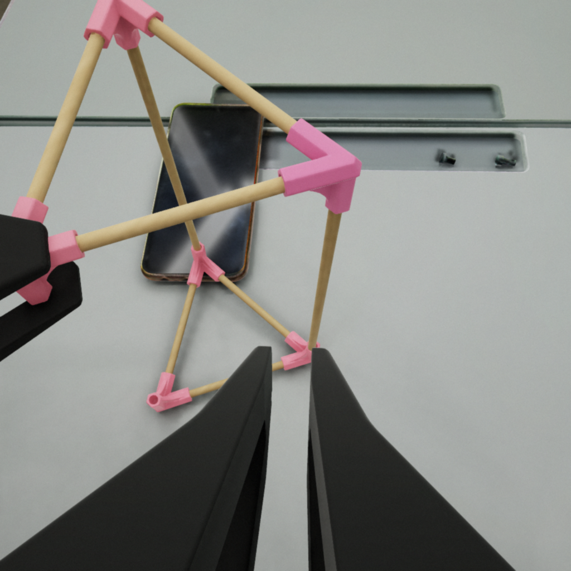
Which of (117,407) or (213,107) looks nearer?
(117,407)

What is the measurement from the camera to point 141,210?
1.454ft

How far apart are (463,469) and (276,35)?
0.410 metres

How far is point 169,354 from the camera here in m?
0.383

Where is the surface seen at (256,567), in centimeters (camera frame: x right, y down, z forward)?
(-1.6, 15.7, 31.9)

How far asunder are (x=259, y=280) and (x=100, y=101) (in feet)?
0.771

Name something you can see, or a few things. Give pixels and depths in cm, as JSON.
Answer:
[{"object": "wooden stick", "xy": [145, 85], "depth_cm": 23.3}]

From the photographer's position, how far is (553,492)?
1.083 feet

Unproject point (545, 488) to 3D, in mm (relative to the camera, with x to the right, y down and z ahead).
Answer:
(150, 117, 331)

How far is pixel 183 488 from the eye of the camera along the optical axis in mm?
62

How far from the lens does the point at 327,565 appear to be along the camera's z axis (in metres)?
0.062

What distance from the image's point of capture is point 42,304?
6.90 inches

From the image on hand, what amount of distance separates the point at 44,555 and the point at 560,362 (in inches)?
14.72

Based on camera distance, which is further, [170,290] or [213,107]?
[213,107]

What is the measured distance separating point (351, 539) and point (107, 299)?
376 mm

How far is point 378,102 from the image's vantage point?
49.5 cm

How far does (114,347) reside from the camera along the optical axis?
1.274 feet

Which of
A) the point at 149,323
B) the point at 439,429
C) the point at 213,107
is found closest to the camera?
the point at 439,429
